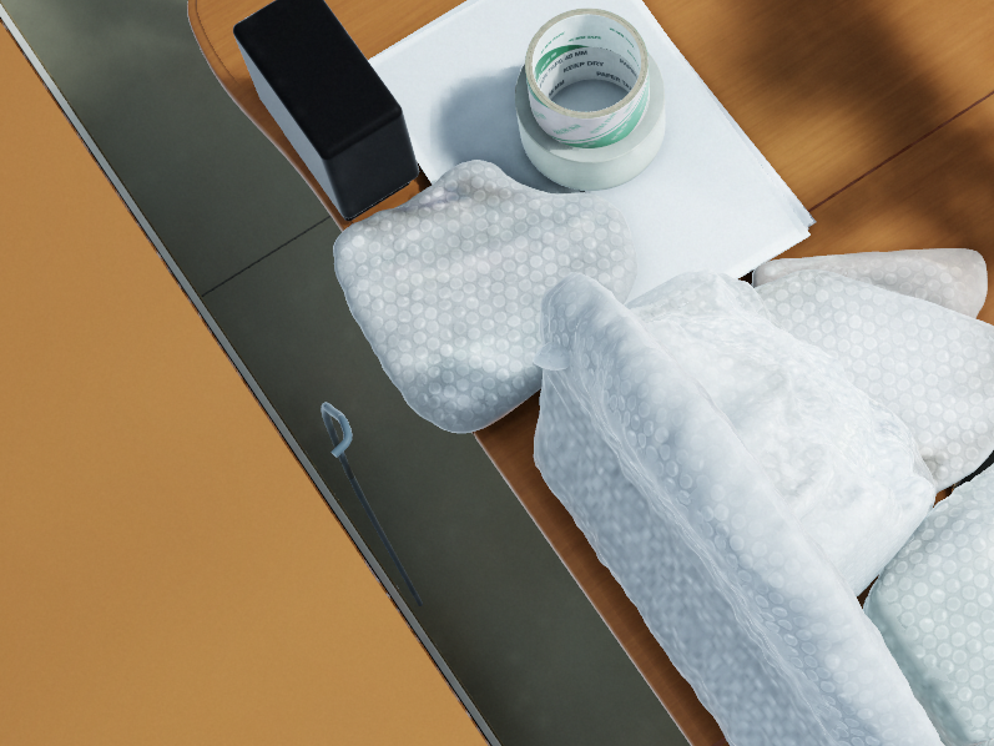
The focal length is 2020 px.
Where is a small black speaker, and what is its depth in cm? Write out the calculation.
Pixel: (372, 167)
Opposite edges: (263, 7), (394, 193)
Apparent span = sqrt((394 - 263)^2 + (193 - 7)^2) = 228 px
True span ≈ 15.5 cm
Distance = focal length * true span / apparent span = 2020 * 15.5 / 228 = 137.3 cm
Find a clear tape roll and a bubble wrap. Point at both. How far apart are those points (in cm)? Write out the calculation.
Clear tape roll: pixel (569, 23), depth ≈ 143.8 cm
Bubble wrap: pixel (474, 257), depth ≈ 145.4 cm
Gap in the image plane ≈ 17.8 cm
Depth gap = 145.4 - 143.8 = 1.6 cm
Distance = sqrt(gap in the image plane^2 + depth gap^2) = sqrt(17.8^2 + 1.6^2) = 17.9 cm
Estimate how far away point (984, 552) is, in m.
1.293
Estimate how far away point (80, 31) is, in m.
2.396
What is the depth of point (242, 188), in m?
2.339
